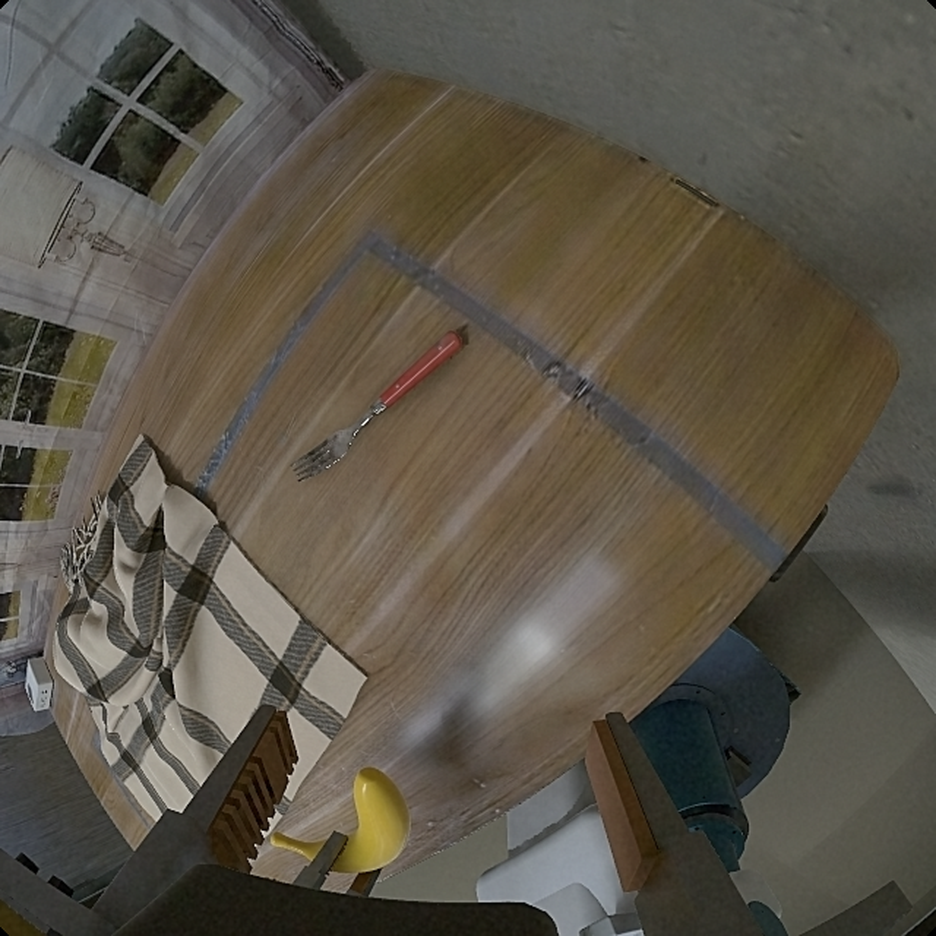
<question>Say whether the yellow toy banana at pixel (382, 824) is less than 10 cm from the pincer tips.</question>
<answer>No.</answer>
<question>Which way is the red-handled fork at pixel (395, 389), left or right of the gripper jaws?</question>
<answer>Left.</answer>
<question>Determine how far the end effector tips are from pixel (601, 329).</question>
<answer>33.0 cm.</answer>
<question>The distance from the gripper fingertips to pixel (674, 288) is what?</question>
<answer>36.4 cm.</answer>
